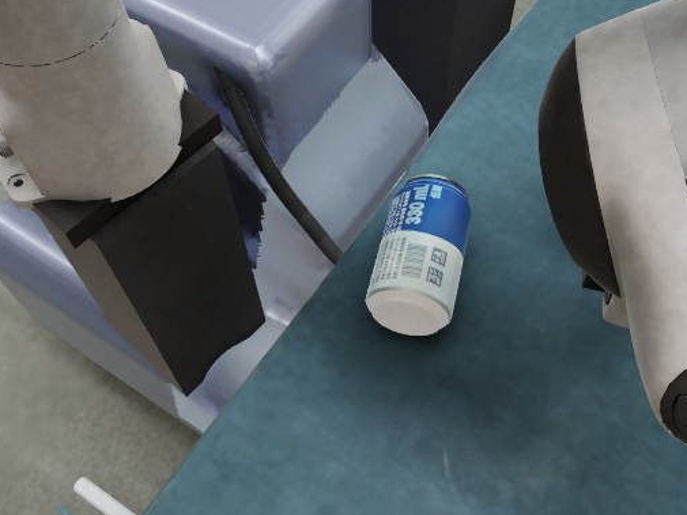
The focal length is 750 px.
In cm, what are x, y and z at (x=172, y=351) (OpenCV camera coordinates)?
(-19.1, 10.4, 83.4)

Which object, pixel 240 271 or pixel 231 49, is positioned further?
pixel 240 271

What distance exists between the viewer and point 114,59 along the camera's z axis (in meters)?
0.552

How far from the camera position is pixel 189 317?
82.1 centimetres

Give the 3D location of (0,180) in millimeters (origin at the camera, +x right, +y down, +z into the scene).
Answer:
(-289, -65, 635)

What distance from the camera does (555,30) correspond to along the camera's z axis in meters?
0.742

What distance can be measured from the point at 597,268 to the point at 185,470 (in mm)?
336

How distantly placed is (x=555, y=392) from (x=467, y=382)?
64 millimetres

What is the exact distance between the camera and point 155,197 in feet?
2.151

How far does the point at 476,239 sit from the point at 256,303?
38.6 cm

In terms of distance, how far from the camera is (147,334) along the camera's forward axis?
79.0 centimetres

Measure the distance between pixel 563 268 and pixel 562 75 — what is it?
1.091 feet

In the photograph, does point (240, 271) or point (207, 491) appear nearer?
point (207, 491)

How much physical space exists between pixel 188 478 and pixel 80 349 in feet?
2.490

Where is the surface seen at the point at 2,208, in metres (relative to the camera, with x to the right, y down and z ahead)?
(-0.485, -0.069, 1.070)

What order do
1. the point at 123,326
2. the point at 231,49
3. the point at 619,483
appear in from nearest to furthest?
the point at 619,483
the point at 231,49
the point at 123,326

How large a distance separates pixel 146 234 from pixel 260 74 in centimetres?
18.6

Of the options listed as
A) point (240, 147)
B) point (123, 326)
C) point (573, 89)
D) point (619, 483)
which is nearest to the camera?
point (573, 89)

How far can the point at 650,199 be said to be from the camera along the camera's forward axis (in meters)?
0.270

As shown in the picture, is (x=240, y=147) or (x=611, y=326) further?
(x=240, y=147)

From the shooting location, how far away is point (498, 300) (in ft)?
1.925

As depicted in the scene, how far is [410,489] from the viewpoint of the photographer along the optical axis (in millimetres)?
512

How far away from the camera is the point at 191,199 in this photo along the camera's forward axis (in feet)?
2.287
